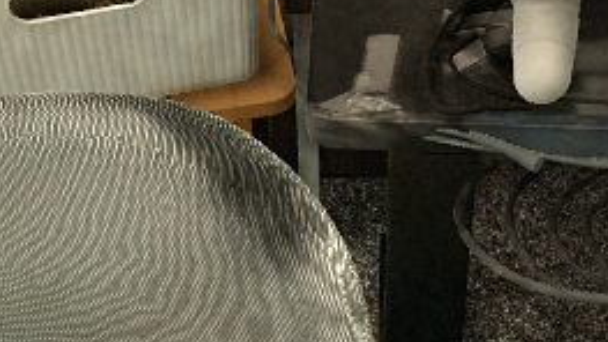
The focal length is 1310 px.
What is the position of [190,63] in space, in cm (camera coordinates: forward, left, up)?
(102.0, 8.8, 8.4)

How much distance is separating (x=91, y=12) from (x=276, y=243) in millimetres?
300

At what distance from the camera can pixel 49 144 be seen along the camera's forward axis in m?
0.76

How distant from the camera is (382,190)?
1.91 meters

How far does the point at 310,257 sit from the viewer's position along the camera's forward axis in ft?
2.45

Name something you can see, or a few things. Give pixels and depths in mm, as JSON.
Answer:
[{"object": "hand controller", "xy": [549, 38], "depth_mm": 753}]

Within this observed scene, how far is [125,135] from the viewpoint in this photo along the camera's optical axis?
29.75 inches

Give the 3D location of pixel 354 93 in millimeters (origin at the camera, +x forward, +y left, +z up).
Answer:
(814, -31, 48)

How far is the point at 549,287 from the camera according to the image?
86.0 centimetres

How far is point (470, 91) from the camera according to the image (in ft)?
2.67

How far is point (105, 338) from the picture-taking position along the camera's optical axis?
80.6 centimetres

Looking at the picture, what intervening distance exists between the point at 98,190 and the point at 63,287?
6.7 cm

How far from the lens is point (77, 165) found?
29.96 inches

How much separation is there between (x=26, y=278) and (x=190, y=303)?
0.328 ft
